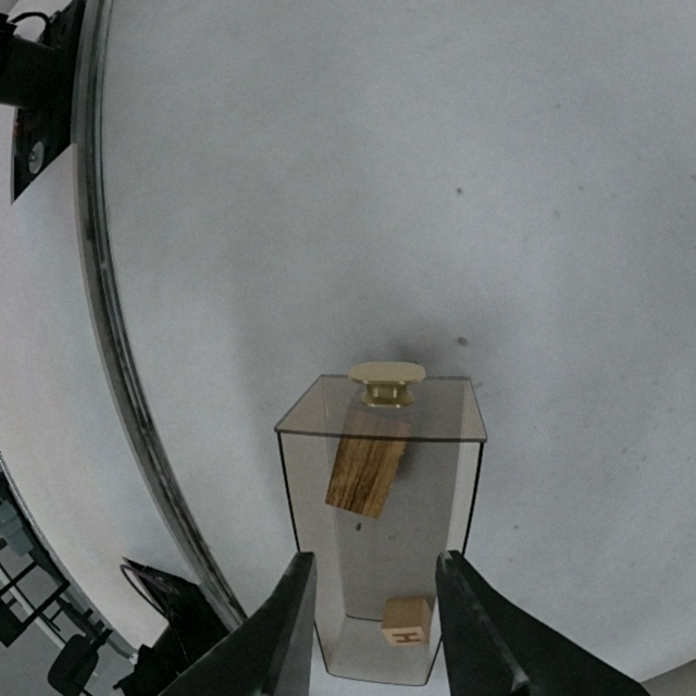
Is the separation between the wood block near (x=373, y=469) and the camera under 8.8 cm?
no
Say which is more distant from the camera: the wooden cube near (x=409, y=625) or the spot at pixel (x=12, y=397).
The spot at pixel (x=12, y=397), it's more distant.
Camera-wise, the spot at pixel (x=88, y=163) or the spot at pixel (x=314, y=157), which is closer?
The spot at pixel (x=314, y=157) is closest.
Range to the spot at pixel (x=523, y=194)?
About 13.8 cm from the camera.
Say whether the spot at pixel (x=305, y=63) is located less than 30 cm from the camera that shot this.
yes
Check whether the distance from the camera to the spot at pixel (x=218, y=98) exceeds 7 cm.
yes
What depth does the camera see the spot at pixel (x=209, y=50) at?
The spot at pixel (x=209, y=50) sits about 14.6 cm away.
